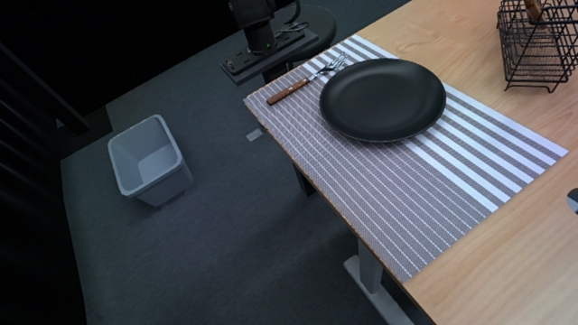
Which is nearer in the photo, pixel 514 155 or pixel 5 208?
pixel 514 155

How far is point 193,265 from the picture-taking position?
1.12m

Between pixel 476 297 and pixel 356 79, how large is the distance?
0.40 meters

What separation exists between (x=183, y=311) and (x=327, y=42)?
1.10 m

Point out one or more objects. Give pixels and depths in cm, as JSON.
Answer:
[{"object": "utensil", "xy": [533, 5], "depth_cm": 35.6}, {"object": "fork", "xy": [329, 68], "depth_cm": 61.3}, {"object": "black round dish", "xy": [409, 90], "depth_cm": 52.4}, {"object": "black wire basket", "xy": [566, 78], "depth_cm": 44.3}]

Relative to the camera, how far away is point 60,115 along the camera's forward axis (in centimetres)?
162.1

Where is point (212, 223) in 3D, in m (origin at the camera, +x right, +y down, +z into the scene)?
(-0.315, 0.252, 1.213)

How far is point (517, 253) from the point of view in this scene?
13.80 inches

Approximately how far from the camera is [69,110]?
64.61 inches

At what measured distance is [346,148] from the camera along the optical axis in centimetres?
48.8

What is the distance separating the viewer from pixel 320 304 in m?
0.95

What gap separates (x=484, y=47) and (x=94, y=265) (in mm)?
1494

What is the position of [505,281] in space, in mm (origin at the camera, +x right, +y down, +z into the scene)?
(248, 136, 337)

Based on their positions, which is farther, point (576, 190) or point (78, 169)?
point (78, 169)

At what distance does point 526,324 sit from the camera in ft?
1.02

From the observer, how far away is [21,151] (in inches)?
47.69

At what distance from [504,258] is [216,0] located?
2.00 meters

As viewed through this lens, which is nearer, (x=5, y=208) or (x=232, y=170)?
(x=5, y=208)
